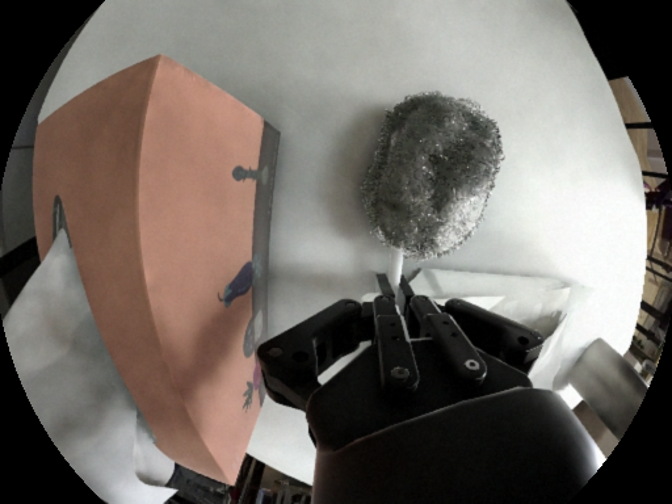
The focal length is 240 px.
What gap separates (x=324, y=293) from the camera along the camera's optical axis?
180 mm

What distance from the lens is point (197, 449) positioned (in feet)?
0.257

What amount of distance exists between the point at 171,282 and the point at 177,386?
4.0 cm

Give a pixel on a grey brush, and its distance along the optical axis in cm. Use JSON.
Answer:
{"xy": [450, 159], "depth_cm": 10.1}

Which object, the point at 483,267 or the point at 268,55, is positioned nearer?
the point at 268,55

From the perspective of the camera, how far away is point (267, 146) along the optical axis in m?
0.128

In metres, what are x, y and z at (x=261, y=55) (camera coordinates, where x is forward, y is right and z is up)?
(0.130, -0.057, 0.150)

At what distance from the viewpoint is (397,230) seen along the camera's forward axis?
12.2cm

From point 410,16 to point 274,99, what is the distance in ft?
0.434

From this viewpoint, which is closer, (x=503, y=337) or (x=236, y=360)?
(x=503, y=337)

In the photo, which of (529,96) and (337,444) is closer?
(337,444)

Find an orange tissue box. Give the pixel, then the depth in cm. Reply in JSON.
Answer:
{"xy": [168, 240], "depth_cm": 5.9}

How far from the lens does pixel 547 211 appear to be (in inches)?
5.93

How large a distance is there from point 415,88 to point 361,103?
42mm

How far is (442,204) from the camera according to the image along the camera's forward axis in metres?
0.110

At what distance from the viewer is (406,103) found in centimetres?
10.9

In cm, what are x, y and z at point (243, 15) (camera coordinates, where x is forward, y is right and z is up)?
(11.6, -7.9, 20.2)

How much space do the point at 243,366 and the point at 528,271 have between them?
249 mm

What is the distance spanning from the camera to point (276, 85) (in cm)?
13.8
